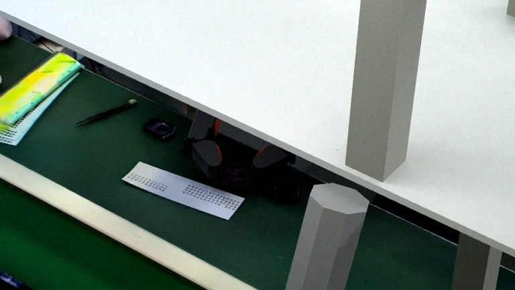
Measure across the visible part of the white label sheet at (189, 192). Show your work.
Physical size ~ 19.5 cm
Edge pixels: (129, 171), (236, 209)
Apparent size = sqrt((236 - 129)**2 + (209 - 171)**2) = 114 px
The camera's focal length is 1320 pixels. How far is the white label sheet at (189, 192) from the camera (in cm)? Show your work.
Distance from the camera = focal length * physical size / apparent size = 1320 * 19.5 / 114 = 225.8 cm
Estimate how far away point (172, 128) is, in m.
2.258
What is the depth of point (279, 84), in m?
1.281
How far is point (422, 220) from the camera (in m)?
2.522
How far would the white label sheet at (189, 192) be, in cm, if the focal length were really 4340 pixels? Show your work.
Distance from the camera = focal length * physical size / apparent size = 4340 * 19.5 / 114 = 742.4 cm
